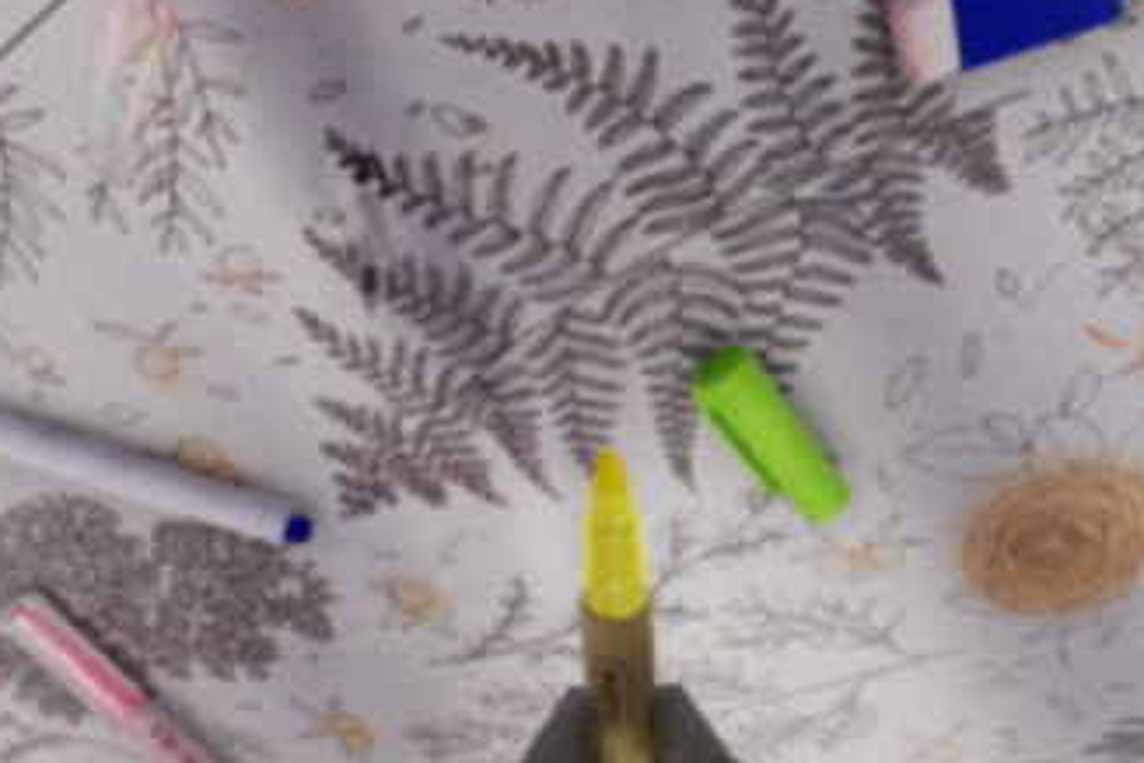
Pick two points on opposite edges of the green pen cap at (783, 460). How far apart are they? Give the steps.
Real size: about 4.3 cm
Opposite edges: (709, 357), (827, 521)
Apparent size = sqrt((827 - 709)^2 + (521 - 357)^2) = 202 px
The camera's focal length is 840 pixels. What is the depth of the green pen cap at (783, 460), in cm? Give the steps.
Distance from the camera = focal length * real size / apparent size = 840 * 4.3 / 202 = 17.9 cm
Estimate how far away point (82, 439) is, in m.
0.190
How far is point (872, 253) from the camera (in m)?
0.155
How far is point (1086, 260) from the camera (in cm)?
15.3
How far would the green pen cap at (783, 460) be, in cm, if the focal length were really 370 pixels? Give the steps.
Distance from the camera = focal length * real size / apparent size = 370 * 4.3 / 202 = 7.9 cm
